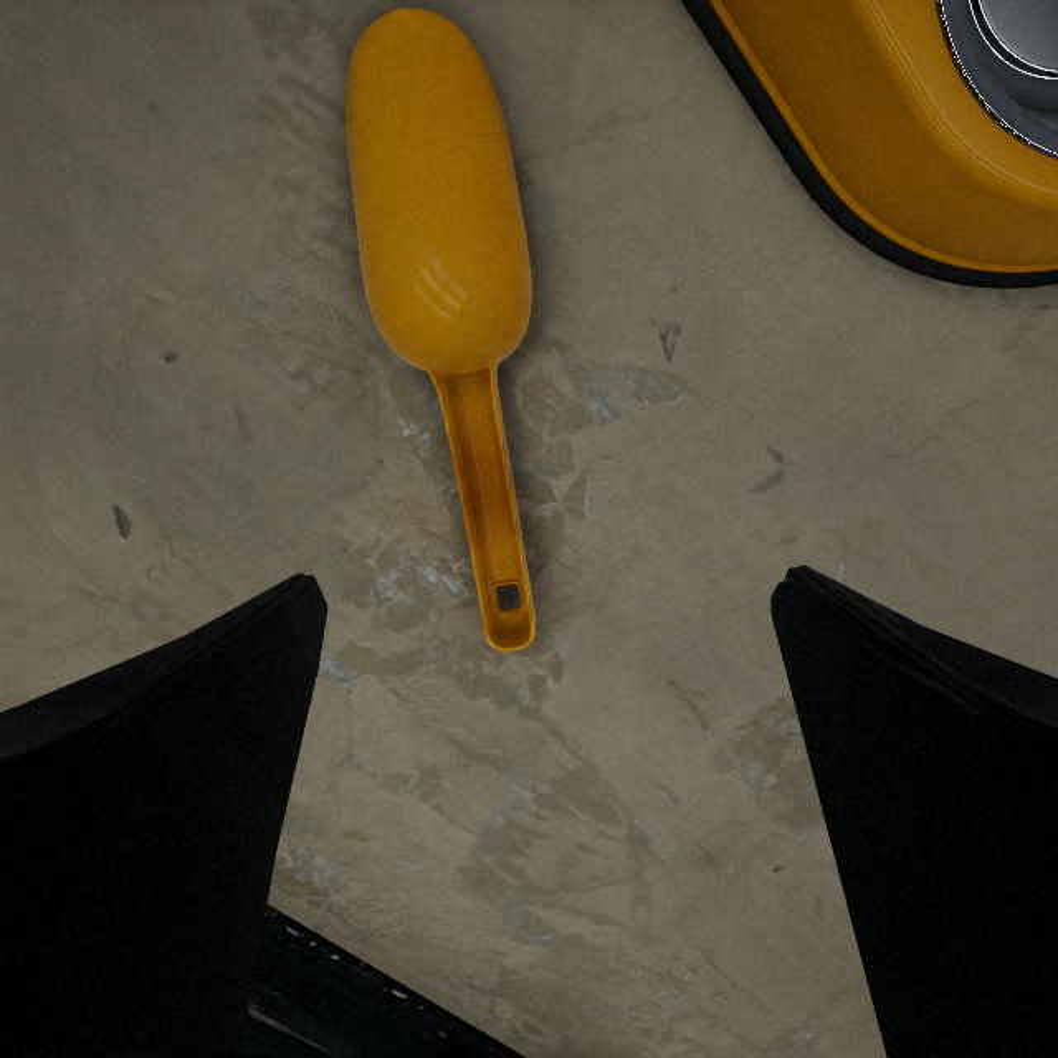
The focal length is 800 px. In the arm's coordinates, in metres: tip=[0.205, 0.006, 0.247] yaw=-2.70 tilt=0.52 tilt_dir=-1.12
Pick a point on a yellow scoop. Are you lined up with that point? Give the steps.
Yellow scoop: at (473, 301)
Going straight down, the gripper lands at: (541, 369)
Error right in the image ≈ -0.022 m
Error up in the image ≈ 0.031 m
Image right, in the arm's axes = (cos(yaw), sin(yaw)) = (cos(-2.70), sin(-2.70)) = (-0.904, -0.427)
Image up, in the arm's axes = (-sin(yaw), cos(yaw)) = (0.427, -0.904)
Move = error right × image right + error up × image up = -0.022 × (-0.904, -0.427) + 0.031 × (0.427, -0.904) = (0.033, -0.019) m
New position = tip + move = (0.205, 0.006) + (0.033, -0.019) = (0.238, -0.013) m
Length of the move = √(0.033² + (-0.019)²) = 0.038 m
Lined up (within 0.02 m)? 0.038 ≥ 0.02, so no
